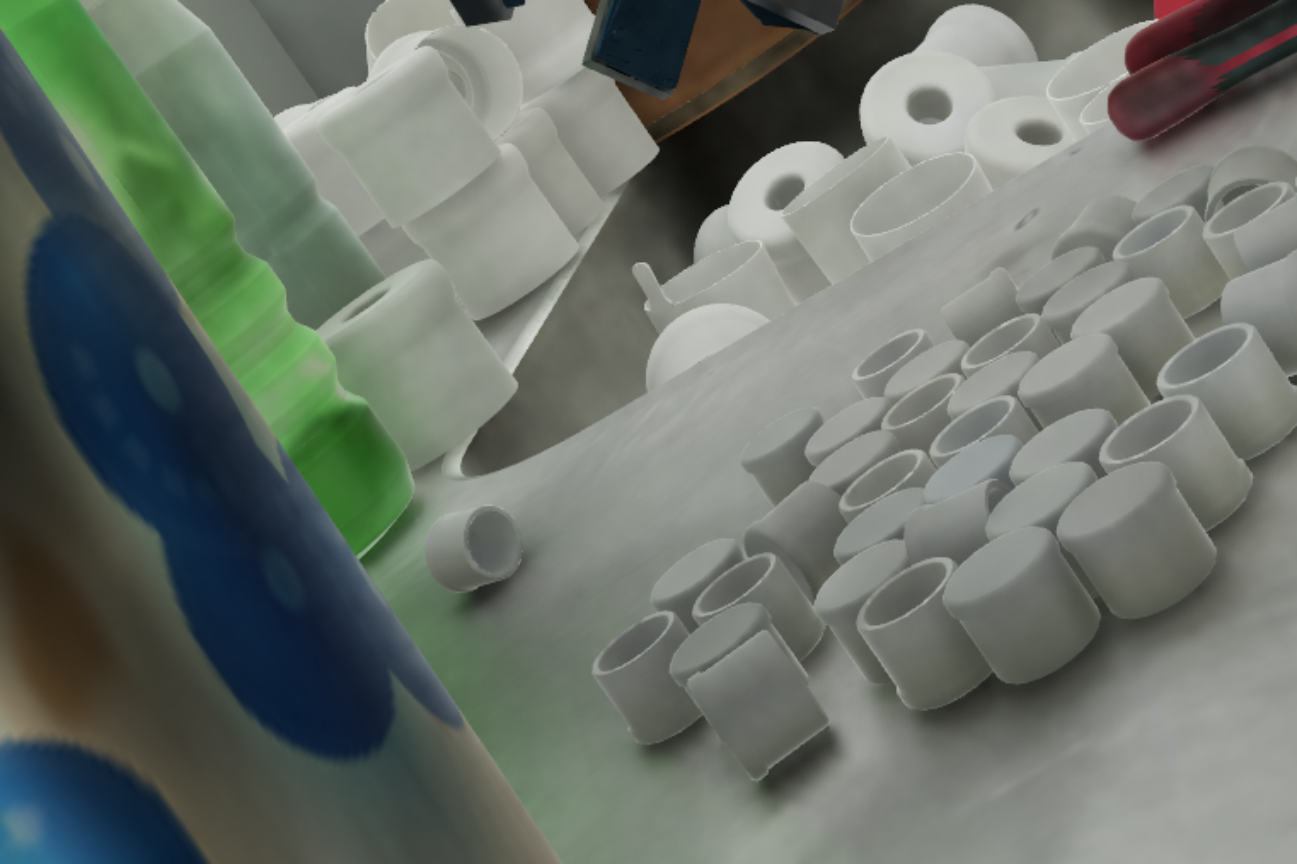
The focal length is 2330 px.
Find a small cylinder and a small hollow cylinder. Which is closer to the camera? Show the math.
Small cylinder: at (1004, 605), depth ≈ 36.3 cm
Small hollow cylinder: at (478, 532), depth ≈ 61.3 cm
Depths: 36.3 < 61.3
Closer: small cylinder
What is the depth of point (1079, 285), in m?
0.47
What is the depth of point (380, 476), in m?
0.71
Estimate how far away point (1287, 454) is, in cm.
38.6
